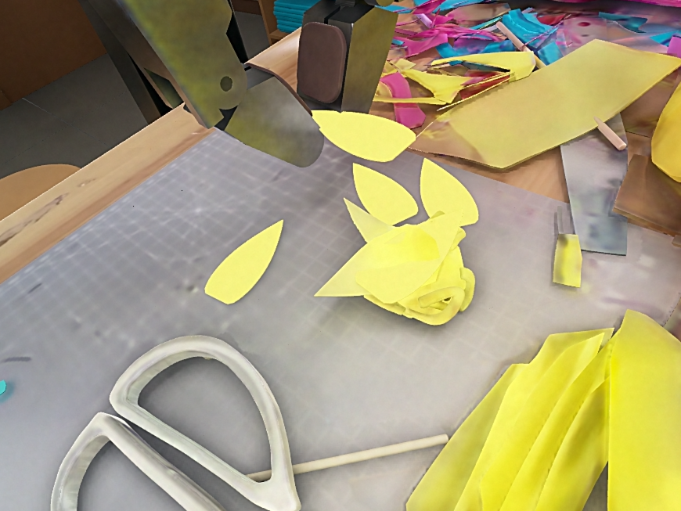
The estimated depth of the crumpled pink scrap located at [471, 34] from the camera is 31.5 centimetres.
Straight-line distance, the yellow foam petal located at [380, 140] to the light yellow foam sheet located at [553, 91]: 14.5 centimetres.
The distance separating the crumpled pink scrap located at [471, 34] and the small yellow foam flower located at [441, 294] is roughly 24.4 centimetres.
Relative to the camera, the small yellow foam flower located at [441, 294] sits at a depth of 16.6 centimetres.
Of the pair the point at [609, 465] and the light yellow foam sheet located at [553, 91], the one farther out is the light yellow foam sheet located at [553, 91].
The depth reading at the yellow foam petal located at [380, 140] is 17.3 centimetres.
